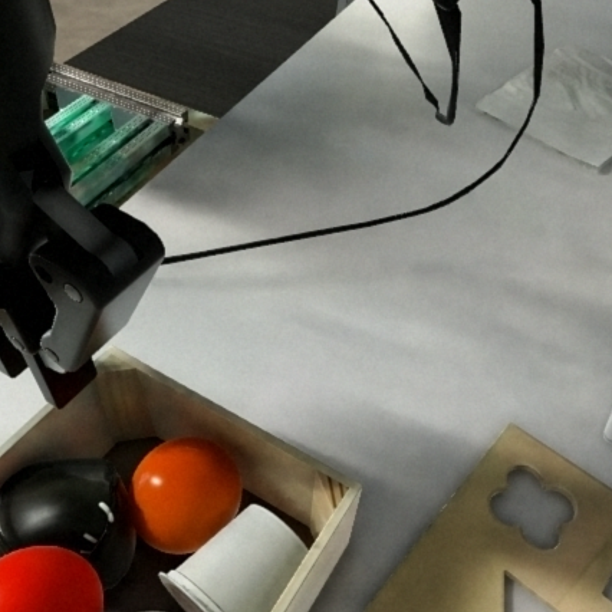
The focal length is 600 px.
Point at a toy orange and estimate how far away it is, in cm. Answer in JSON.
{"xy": [180, 494], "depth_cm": 24.2}
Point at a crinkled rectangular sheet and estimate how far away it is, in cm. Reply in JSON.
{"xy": [568, 119], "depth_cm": 54.1}
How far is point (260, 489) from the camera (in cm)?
28.8
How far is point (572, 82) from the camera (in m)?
0.581
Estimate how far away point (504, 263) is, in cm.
42.1
